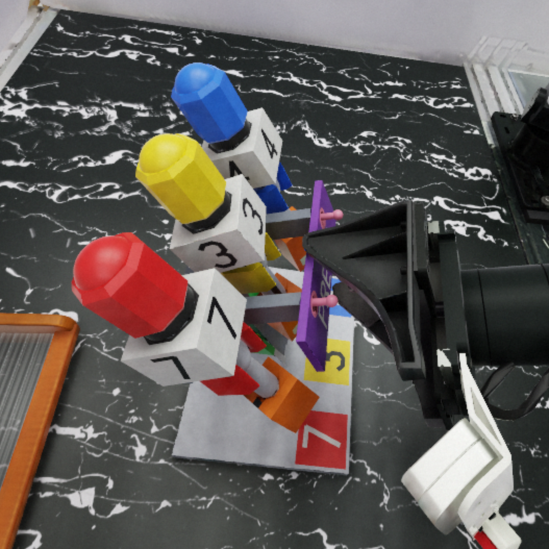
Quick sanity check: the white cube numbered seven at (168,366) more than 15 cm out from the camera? yes
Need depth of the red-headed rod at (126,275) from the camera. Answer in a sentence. The camera sees the red-headed rod at (126,275) at a depth of 22.2 cm.
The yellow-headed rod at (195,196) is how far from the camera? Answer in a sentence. The camera sees the yellow-headed rod at (195,196) at a depth of 26.8 cm.
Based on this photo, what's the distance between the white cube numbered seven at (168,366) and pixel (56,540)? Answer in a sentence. distance from the white cube numbered seven at (168,366) to pixel (56,540) is roughly 23.4 cm
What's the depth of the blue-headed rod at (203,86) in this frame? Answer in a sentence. The blue-headed rod at (203,86) lies at roughly 28.7 cm from the camera.
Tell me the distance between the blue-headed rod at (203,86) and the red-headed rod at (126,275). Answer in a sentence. The estimated distance from the red-headed rod at (126,275) to the blue-headed rod at (203,86) is 13.5 cm.
